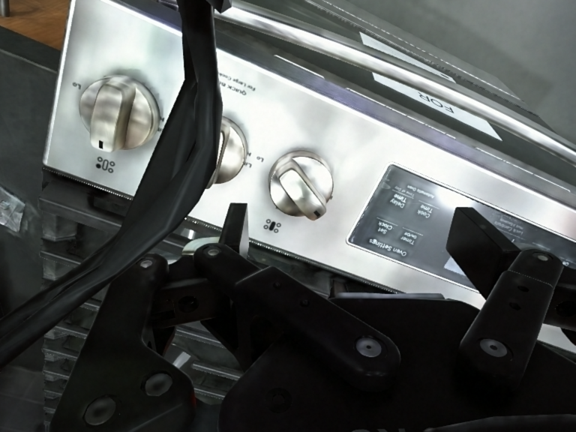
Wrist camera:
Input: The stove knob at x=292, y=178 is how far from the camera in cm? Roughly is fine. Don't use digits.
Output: Twenty-six centimetres
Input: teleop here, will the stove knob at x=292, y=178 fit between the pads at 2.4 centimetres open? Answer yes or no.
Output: No
